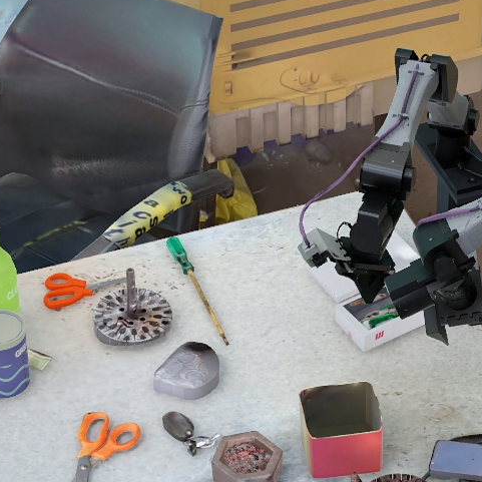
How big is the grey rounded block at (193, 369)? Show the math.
True size ≈ 10.7 cm
Endpoints: (169, 394), (213, 350)
Size in the image = sqrt((213 - 169)^2 + (394 - 350)^2) = 62 px
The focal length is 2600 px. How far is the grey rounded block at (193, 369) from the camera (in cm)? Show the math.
Depth = focal length * true size / size in the image = 2600 * 10.7 / 62 = 448.7 cm
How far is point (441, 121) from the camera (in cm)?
460.7
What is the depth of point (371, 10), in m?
5.319
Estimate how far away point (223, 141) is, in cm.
536.0
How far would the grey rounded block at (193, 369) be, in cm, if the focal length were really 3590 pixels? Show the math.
Depth = focal length * true size / size in the image = 3590 * 10.7 / 62 = 619.6 cm
